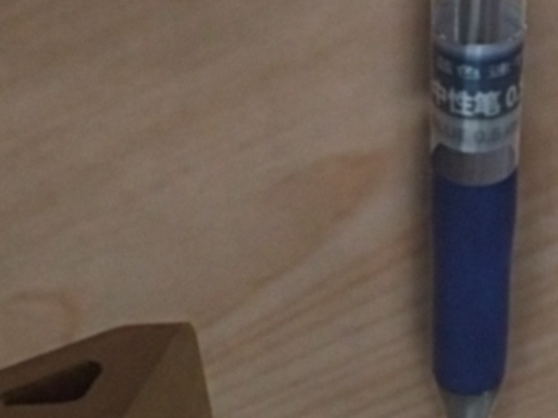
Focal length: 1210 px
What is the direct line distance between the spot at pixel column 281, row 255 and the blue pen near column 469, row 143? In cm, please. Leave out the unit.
3.9
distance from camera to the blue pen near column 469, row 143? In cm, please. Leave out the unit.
14.2
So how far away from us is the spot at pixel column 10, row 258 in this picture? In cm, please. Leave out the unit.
17.5
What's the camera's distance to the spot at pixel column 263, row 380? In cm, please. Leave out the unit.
18.7
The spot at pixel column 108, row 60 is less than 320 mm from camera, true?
Yep.
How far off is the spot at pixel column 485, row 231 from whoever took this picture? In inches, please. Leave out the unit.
5.9
